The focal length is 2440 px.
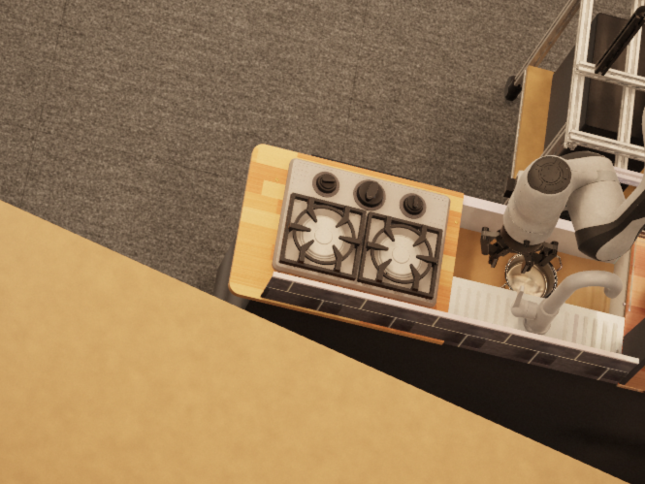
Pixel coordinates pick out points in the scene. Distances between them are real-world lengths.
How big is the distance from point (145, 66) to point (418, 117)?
0.562 meters

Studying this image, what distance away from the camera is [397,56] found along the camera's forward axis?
4992 mm

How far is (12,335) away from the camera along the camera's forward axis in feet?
12.422

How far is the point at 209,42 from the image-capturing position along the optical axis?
16.072ft

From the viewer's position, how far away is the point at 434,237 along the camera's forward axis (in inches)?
166.85

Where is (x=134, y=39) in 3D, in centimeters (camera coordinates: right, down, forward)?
(-37.4, -40.3, 486.0)

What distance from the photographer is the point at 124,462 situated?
3.750m

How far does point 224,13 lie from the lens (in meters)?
4.933

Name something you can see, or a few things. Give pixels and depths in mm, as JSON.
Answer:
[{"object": "tap spout", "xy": [599, 276], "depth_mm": 4044}, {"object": "knob", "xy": [374, 197], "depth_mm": 4227}]

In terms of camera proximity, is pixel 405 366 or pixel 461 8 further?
pixel 461 8

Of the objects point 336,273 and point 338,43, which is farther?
point 338,43

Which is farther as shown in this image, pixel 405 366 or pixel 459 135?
pixel 459 135

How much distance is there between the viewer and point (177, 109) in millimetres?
4822

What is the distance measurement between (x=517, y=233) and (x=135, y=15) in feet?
3.739

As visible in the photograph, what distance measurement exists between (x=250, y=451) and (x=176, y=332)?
0.736 feet

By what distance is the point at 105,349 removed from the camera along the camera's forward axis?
381.4 cm

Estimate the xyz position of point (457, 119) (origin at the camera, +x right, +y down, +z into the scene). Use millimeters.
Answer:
(274, -248, 4968)

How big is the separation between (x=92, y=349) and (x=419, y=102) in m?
1.357
